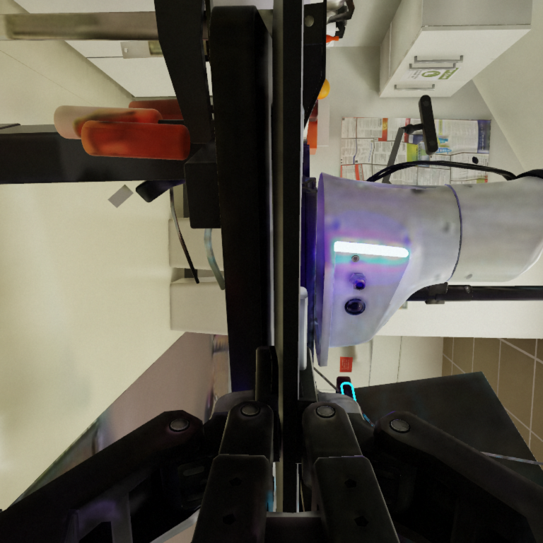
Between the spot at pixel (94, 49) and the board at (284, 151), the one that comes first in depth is the board at (284, 151).
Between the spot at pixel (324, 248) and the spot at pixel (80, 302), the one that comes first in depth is the spot at pixel (324, 248).
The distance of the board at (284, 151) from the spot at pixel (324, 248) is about 328mm.
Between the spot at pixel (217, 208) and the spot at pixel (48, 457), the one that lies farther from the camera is the spot at pixel (48, 457).
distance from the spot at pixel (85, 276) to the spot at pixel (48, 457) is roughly 621mm
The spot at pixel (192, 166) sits 279mm from the camera.
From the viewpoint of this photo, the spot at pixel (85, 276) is 1639mm away.
